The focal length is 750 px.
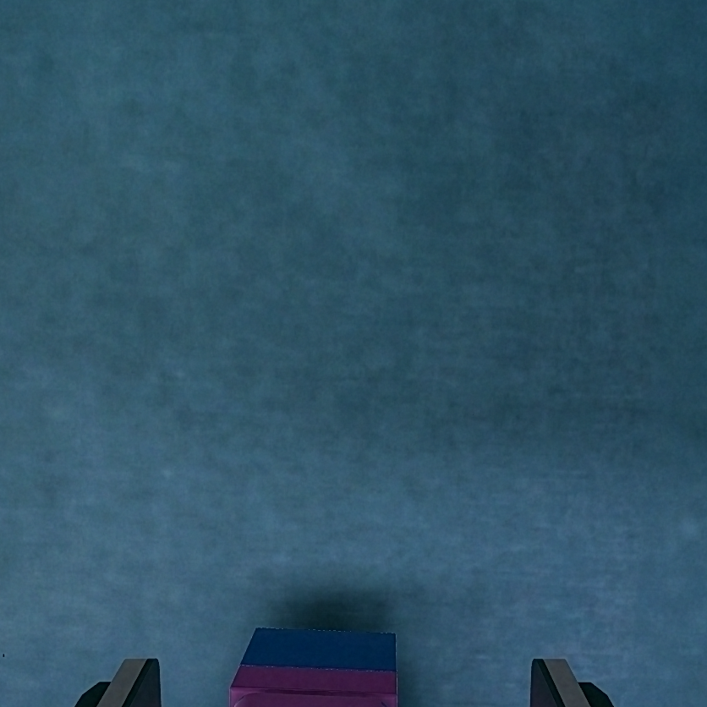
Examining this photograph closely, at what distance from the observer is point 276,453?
0.341 meters

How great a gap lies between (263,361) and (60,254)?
0.331 feet

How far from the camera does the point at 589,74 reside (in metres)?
0.321

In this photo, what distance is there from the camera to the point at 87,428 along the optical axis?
1.119 ft

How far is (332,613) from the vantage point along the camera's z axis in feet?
1.148

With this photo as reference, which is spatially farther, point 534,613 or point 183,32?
point 534,613

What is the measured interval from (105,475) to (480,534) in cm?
17.6

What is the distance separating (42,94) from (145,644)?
0.254 m

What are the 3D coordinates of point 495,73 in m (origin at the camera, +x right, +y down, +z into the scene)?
(0.061, -0.119, 0.322)

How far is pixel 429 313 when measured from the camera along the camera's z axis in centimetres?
33.4

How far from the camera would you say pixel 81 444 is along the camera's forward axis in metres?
0.342

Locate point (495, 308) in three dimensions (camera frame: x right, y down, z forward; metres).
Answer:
(0.064, -0.020, 0.333)

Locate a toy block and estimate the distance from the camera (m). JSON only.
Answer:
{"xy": [317, 641], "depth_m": 0.316}

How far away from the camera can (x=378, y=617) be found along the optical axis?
35.0 centimetres

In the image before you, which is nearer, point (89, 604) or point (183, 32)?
point (183, 32)

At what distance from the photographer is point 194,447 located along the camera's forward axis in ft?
1.121

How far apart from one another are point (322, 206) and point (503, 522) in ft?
0.544
